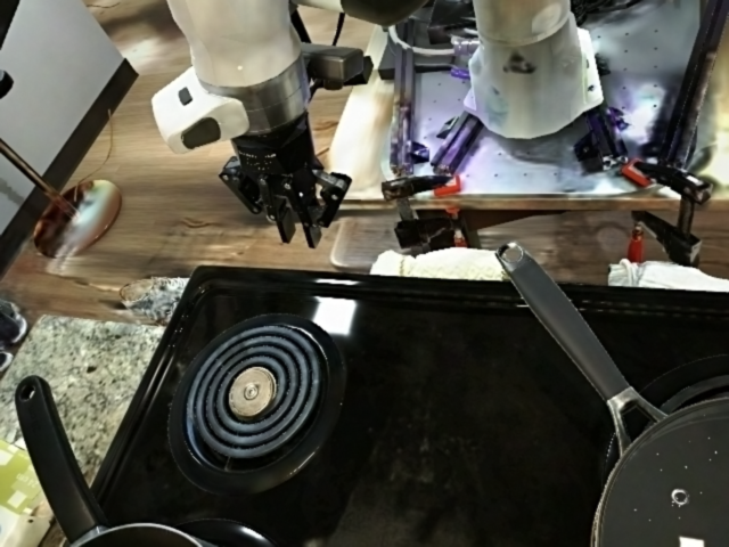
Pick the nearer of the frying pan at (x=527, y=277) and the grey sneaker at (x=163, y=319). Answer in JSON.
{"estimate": "frying pan"}
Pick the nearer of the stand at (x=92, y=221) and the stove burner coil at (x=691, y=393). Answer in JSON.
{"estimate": "stove burner coil"}
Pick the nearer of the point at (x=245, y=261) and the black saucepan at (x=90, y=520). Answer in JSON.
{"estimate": "black saucepan at (x=90, y=520)"}
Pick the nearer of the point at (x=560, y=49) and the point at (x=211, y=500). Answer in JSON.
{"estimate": "point at (x=211, y=500)"}
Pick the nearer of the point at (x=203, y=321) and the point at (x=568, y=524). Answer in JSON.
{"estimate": "point at (x=568, y=524)"}
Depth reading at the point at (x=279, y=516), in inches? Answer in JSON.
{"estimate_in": 21}
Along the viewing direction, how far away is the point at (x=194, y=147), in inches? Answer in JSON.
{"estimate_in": 19}
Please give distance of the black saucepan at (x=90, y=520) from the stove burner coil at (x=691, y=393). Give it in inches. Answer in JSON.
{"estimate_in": 19}
